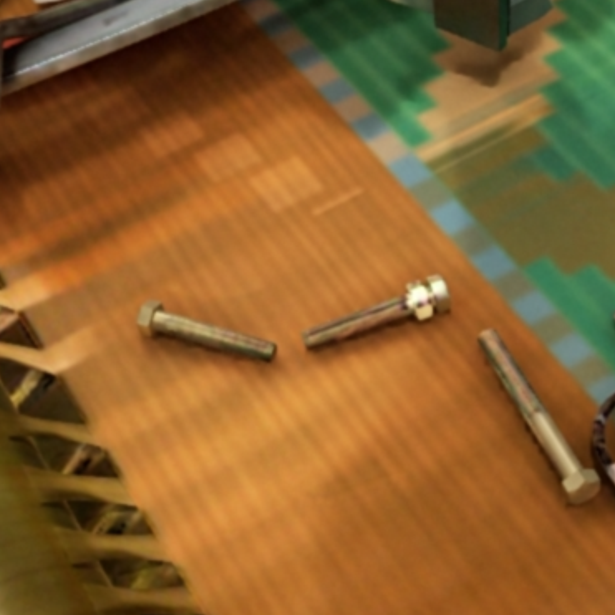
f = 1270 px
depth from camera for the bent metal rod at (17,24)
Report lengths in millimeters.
393
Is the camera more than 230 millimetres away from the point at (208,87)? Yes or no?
Yes.
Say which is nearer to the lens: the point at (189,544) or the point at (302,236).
point at (189,544)
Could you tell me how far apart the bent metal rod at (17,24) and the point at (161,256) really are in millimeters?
86
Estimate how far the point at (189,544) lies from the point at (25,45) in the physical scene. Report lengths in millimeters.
171
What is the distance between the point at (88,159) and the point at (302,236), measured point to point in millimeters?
77
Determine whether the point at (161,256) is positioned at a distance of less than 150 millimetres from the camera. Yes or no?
No.
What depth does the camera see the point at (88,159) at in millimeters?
401
